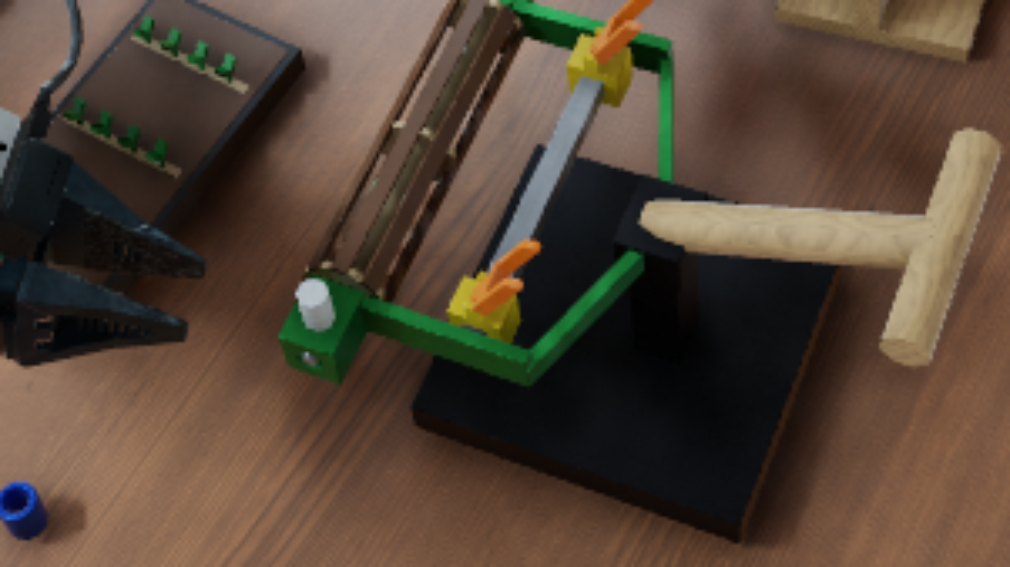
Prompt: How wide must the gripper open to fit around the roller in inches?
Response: Maybe 1.7 in.

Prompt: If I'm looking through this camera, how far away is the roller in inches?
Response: I'd estimate 39.9 in.

